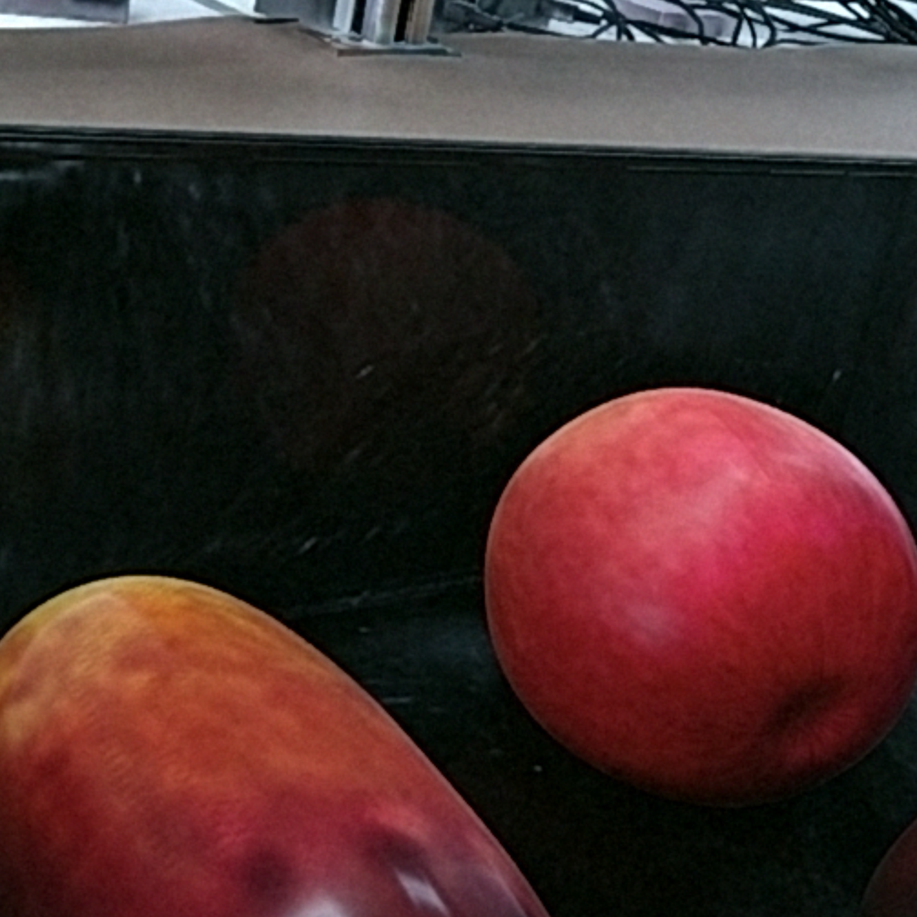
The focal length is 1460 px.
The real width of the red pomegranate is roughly 8 centimeters.
